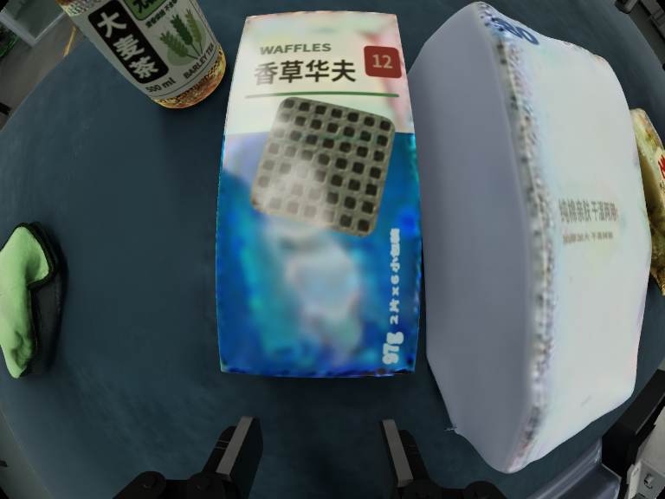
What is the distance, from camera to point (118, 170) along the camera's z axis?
0.178 metres

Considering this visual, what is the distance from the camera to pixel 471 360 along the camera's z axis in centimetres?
11.5

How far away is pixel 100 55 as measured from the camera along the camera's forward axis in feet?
0.607

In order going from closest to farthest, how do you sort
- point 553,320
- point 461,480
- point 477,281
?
point 553,320
point 477,281
point 461,480

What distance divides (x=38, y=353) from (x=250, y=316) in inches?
10.51

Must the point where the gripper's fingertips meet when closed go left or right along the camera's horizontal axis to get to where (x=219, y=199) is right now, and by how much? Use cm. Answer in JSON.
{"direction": "left", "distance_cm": 4.7}

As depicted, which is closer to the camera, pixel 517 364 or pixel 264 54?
pixel 517 364

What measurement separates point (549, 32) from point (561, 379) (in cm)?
36.4

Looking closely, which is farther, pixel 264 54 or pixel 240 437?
pixel 264 54

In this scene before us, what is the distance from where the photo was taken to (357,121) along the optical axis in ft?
0.421

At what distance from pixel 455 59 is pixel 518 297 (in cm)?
11.2

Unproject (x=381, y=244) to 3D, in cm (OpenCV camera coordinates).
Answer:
(2.2, -0.2, 12.6)

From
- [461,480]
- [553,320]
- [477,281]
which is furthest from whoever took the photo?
[461,480]

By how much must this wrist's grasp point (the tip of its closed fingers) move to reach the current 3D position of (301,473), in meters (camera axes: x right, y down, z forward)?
(-0.017, 0.090, 0.066)

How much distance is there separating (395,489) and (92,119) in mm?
344

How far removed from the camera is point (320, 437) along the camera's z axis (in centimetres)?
16.9

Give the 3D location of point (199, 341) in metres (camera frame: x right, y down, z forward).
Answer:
(-0.092, 0.064, 0.173)

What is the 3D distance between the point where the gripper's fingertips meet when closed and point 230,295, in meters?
0.077

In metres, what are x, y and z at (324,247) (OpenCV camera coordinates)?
(-0.004, -0.001, 0.126)

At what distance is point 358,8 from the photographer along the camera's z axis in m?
0.185

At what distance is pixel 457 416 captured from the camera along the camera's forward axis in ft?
0.403

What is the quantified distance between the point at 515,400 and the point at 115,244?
0.266 m

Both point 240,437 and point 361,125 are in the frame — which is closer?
point 240,437

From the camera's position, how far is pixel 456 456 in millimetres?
168

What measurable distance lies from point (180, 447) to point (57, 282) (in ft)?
0.588

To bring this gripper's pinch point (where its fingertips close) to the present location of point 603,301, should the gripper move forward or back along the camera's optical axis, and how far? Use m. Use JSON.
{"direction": "back", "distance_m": 0.023}

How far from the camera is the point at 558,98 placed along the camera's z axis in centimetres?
7.7
